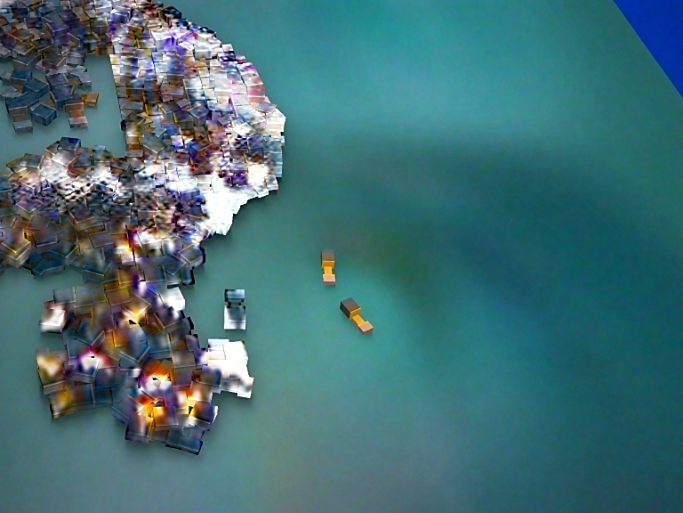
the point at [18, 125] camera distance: 56.1 centimeters
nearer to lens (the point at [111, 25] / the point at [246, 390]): the point at [246, 390]
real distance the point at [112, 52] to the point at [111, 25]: 2.2 centimeters
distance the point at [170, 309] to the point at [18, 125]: 14.1 centimeters
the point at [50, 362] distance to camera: 46.0 centimeters
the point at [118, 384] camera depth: 45.8 centimeters
